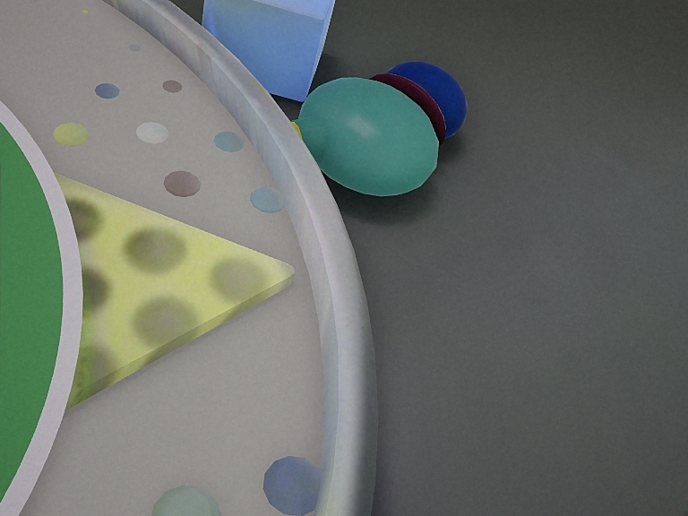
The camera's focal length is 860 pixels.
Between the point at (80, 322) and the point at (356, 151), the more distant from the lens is the point at (356, 151).
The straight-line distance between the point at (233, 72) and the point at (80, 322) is 7.4 cm.
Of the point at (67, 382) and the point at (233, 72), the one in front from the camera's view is the point at (67, 382).
